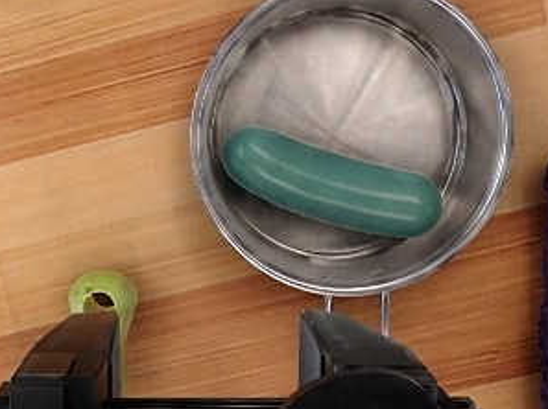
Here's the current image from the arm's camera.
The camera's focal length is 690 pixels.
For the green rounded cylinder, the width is 2.3 centimetres.
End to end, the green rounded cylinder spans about 7.2 centimetres.
